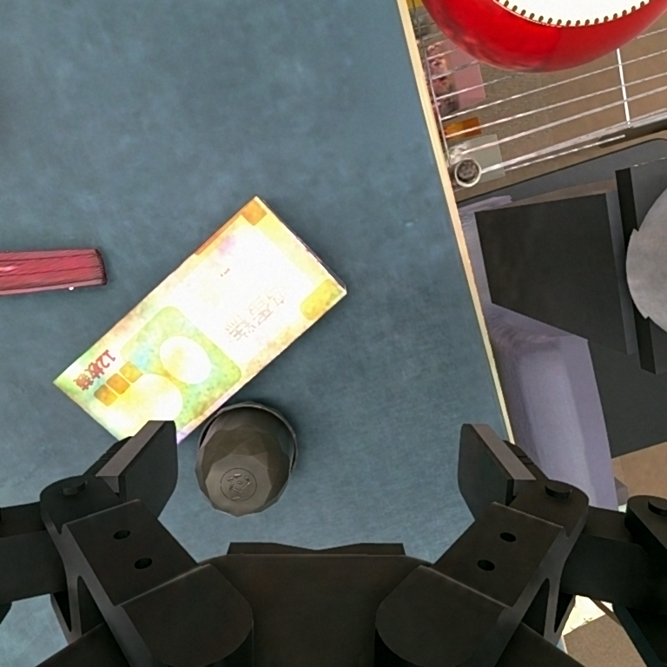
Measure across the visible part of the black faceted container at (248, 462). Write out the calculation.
Actual size: about 6.9 cm
Edges: (200, 446), (289, 476)
Size in pixels = sqrt((289 - 200)^2 + (476 - 446)^2) = 94 px
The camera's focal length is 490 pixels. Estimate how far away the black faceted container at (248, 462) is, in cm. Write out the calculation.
Distance from the camera = focal length * actual size / size in pixels = 490 * 6.9 / 94 = 36.0 cm
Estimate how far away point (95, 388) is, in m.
0.355
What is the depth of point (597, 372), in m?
1.009
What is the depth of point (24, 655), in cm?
45.5
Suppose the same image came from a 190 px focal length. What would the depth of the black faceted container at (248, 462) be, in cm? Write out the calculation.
Distance from the camera = focal length * actual size / size in pixels = 190 * 6.9 / 94 = 13.9 cm
